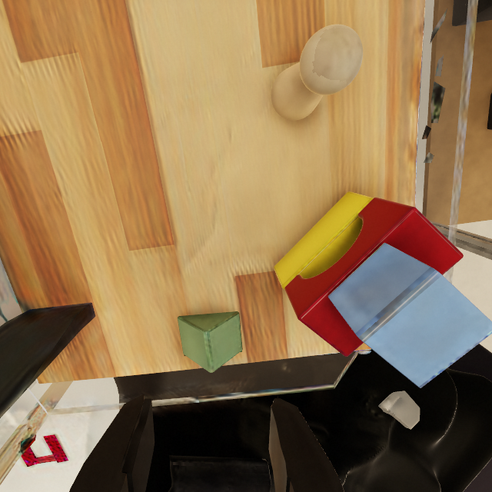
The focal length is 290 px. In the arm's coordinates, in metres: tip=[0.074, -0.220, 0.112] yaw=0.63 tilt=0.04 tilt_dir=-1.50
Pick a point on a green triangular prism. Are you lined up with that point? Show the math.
Green triangular prism: pixel (200, 337)
Going straight down, the gripper lands at: (215, 348)
Offset right in the picture ≈ -0.009 m
Offset up in the picture ≈ 0.008 m
Picture right, in the arm's axes = (cos(yaw), sin(yaw)) = (cos(0.63), sin(0.63)) = (0.808, 0.589)
Picture up, in the arm's axes = (-sin(yaw), cos(yaw)) = (-0.589, 0.808)
Move = offset right * picture right + offset up * picture up = -0.009 * (0.808, 0.589) + 0.008 * (-0.589, 0.808) = (-0.012, 0.001) m
Goal = tip + move = (0.074, -0.220) + (-0.012, 0.001) = (0.062, -0.219) m
Distance to move = sqrt((-0.012)^2 + 0.001^2) = 0.012 m
Lined up (within 0.02 m)? 0.012 < 0.02, so yes
